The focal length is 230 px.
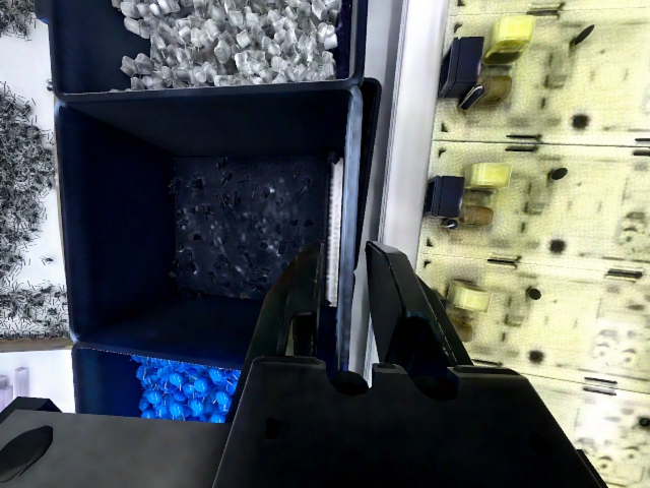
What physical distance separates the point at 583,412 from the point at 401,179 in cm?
17.0

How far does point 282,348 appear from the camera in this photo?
0.160 feet

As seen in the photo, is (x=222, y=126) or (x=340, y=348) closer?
(x=340, y=348)

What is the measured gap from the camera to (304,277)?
6.8 cm

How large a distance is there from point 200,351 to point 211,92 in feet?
0.354

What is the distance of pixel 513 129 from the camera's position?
0.127m

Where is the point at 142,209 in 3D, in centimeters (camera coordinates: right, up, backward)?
(-10.7, 2.0, -13.6)

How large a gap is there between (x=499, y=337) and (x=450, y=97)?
14.1cm

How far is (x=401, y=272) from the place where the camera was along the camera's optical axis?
0.069 meters

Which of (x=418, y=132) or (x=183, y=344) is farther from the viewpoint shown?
(x=418, y=132)

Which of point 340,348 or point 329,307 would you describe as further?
point 329,307

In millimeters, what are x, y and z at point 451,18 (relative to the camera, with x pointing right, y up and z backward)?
(69, 123, -127)

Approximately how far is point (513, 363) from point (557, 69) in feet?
0.535

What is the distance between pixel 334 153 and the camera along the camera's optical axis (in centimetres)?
12.9

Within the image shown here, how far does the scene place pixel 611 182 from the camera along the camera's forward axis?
0.399 feet

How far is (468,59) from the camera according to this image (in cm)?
11.3

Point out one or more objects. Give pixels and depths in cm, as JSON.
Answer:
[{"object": "metal rail", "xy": [413, 31], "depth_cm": 12.8}, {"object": "shallow white tray", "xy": [18, 65], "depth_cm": 22.0}]

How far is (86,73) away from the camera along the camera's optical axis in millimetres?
108
